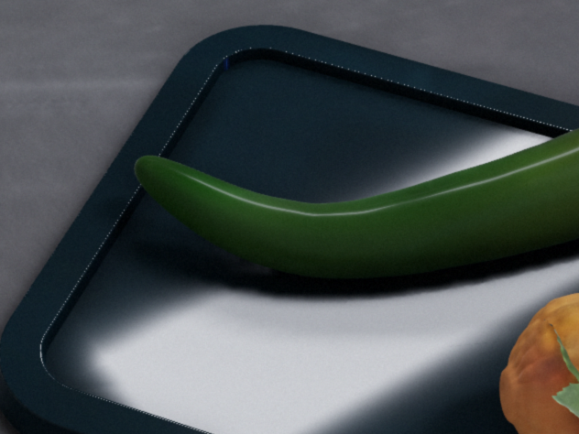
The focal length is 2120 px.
How far is the green pepper seen at 424,228 from where the picture was taken? Roughly is fine. Tell me briefly.
=> Around 54 centimeters.
Check if point 169,14 is closer to camera than point 436,257. Write 1 for yes and 0 for no.
=> 0
Depth of point 241,385 from the viewer? Roughly is fine. Tell me briefly.
=> Maybe 53 centimeters.
Please tell me whether point 429,59 or point 245,333 is farther from the camera. Answer in a sentence.
=> Point 429,59 sits farther back.
From the camera, how far is point 506,274? Roughly is fine. Tell me briefly.
=> 56 centimeters, roughly.
What distance separates point 567,250 from the camera? Roughly is fine. Tell me briefly.
=> Depth: 57 centimeters.
Give an estimate of the distance between the green pepper seen at 424,228 and point 169,14. Roughly is fine. Answer in a sentence.
=> They're about 14 centimeters apart.
